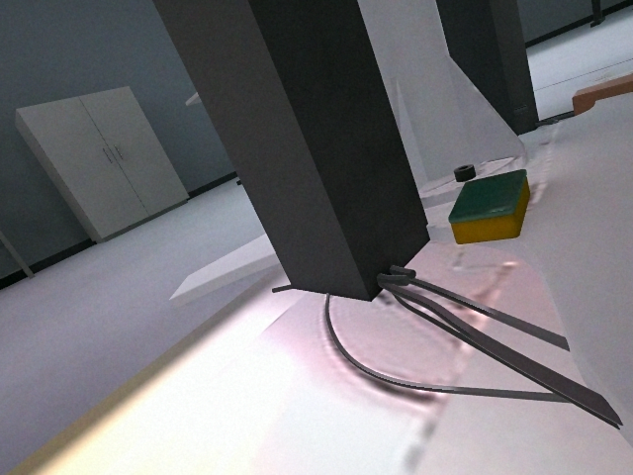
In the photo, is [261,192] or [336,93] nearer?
[336,93]

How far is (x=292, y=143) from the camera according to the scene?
12.10 inches

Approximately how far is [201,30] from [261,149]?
0.403ft

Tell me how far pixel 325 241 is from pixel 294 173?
0.078m

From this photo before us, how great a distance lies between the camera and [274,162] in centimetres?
34.0

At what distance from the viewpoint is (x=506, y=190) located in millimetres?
335

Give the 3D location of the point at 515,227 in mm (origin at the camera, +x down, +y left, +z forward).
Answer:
(-10, -184, 304)

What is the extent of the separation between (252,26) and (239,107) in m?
0.081

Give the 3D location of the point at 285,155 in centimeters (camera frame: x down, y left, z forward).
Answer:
(-8.0, 3.1, 32.3)

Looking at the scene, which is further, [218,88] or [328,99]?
[218,88]

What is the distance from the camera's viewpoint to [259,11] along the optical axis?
266 mm

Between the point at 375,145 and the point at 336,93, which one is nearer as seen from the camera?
the point at 336,93

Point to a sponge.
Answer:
[497,214]

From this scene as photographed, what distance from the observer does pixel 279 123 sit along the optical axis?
30.5cm

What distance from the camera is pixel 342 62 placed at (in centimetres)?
32.6

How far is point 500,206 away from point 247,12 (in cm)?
27.8

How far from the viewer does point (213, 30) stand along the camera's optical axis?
304 mm

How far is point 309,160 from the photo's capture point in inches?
11.93
